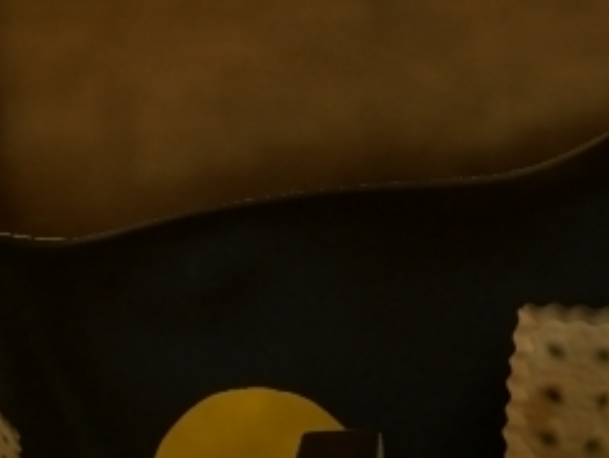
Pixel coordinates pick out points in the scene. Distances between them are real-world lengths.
The spot at pixel (x=585, y=285) to the spot at pixel (x=353, y=304), how far?
26 mm
The spot at pixel (x=165, y=15): more than 100 mm from the lens or not?
Yes
Along the viewing direction, how far away is the spot at pixel (x=270, y=287)?
185 mm
Compute the depth of the spot at pixel (x=155, y=451) in camera coordinates.
190 mm
I'd like the distance from the camera to the spot at pixel (x=590, y=69).
194 mm
I want to know how far the spot at pixel (x=353, y=304) is from the camera.
180 mm
So how far is the spot at pixel (x=165, y=15) from the spot at pixel (x=270, y=211)?
44 mm
